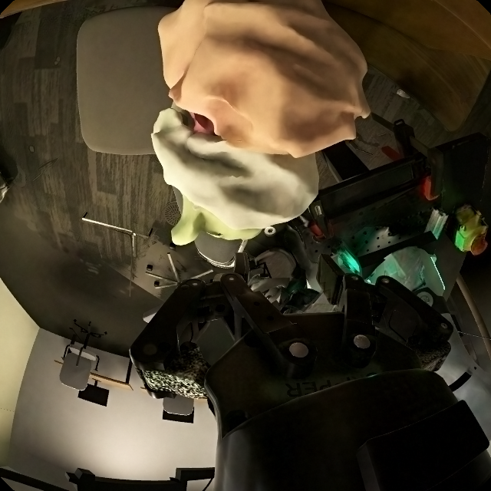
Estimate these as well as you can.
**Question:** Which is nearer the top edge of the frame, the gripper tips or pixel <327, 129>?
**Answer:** pixel <327, 129>

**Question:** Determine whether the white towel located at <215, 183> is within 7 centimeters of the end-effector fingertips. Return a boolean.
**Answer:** false

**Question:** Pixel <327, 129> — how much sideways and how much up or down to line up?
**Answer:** 3.9 centimeters right and 10.2 centimeters up

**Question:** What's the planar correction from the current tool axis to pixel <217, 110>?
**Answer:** 4.9 centimeters left and 11.6 centimeters up

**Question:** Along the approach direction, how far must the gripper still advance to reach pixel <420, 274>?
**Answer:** 12.8 centimeters

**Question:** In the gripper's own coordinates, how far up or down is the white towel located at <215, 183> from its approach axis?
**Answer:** 5.1 centimeters up

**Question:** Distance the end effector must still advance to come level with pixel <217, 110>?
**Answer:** 3.6 centimeters

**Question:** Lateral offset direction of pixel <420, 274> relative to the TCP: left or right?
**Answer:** right

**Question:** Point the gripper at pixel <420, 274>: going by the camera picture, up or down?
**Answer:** down

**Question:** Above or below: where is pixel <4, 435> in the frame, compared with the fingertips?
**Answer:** below

